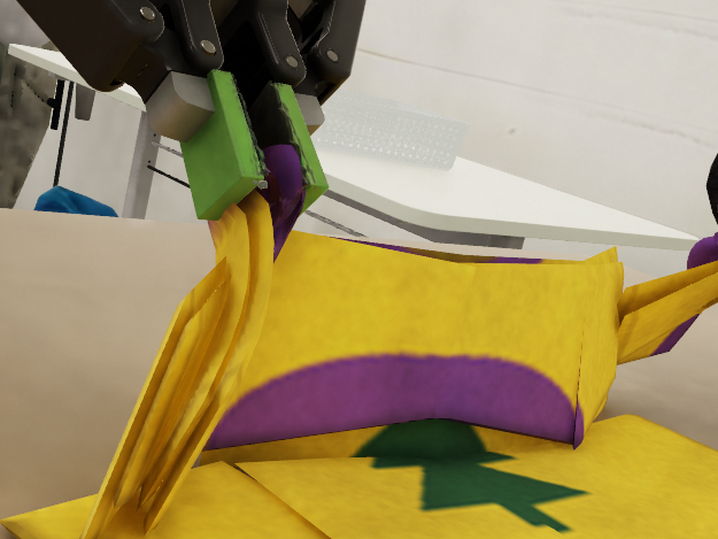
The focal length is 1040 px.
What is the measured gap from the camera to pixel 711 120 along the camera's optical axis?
208.0 centimetres

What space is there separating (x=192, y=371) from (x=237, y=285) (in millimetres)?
27

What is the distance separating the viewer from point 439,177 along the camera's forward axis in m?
1.493

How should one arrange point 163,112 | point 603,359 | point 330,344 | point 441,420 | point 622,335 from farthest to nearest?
point 622,335 → point 603,359 → point 441,420 → point 330,344 → point 163,112

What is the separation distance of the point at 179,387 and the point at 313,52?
118 mm

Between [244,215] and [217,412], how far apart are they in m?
0.062

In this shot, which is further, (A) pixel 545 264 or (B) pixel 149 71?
(A) pixel 545 264

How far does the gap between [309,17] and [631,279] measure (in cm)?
65.9

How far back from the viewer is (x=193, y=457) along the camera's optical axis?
263 mm

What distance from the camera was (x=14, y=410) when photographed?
0.357 meters

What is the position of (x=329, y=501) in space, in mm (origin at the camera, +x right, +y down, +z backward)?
(-9, 73, -327)

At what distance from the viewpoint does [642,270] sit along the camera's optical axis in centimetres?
218.3

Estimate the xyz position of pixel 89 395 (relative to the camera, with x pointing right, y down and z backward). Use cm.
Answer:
(-10.0, 4.7, -38.6)

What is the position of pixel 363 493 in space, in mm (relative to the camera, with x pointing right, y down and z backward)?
(1, 73, -341)

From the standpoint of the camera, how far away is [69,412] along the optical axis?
0.367m

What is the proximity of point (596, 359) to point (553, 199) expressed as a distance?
113.4cm

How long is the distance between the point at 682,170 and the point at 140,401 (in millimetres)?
2008

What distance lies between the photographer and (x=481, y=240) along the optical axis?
1.441 m

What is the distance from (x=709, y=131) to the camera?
208.3 centimetres

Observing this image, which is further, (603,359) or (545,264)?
(603,359)

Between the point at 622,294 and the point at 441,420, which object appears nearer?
the point at 441,420

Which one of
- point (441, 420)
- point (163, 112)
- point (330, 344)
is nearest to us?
point (163, 112)

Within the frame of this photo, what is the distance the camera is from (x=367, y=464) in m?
0.369
